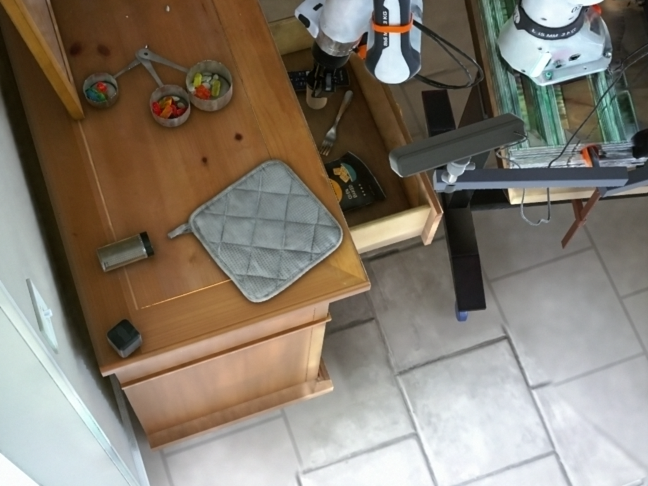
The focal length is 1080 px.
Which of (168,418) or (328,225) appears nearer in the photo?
(328,225)

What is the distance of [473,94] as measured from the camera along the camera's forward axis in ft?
7.741

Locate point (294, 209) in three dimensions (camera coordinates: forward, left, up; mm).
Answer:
(1901, 52, 60)

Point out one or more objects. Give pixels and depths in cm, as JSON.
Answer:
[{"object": "large metal measuring cup", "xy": [218, 101], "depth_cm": 195.2}, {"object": "cloth pot holder", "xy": [286, 240], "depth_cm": 188.0}, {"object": "steel measuring cup", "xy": [164, 93], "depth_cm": 198.0}, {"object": "metal utensil", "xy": [347, 101], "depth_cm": 229.1}]

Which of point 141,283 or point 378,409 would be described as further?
point 378,409

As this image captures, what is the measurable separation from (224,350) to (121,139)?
1.497ft

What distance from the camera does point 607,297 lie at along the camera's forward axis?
281.3 cm

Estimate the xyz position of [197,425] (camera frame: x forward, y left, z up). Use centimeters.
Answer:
(251.9, 29.6, -42.7)

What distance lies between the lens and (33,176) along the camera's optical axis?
216.5cm

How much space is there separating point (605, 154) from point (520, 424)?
2.870ft

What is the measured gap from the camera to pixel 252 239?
1.879 metres

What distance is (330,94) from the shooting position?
2108 millimetres

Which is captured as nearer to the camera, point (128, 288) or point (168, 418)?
point (128, 288)

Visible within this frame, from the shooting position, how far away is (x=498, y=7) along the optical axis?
217.7cm

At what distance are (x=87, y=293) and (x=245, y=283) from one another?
0.271 metres

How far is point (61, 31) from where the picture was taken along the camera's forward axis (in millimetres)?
2029

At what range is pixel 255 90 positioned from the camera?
2.001 metres

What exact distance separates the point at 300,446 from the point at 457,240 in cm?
63.9
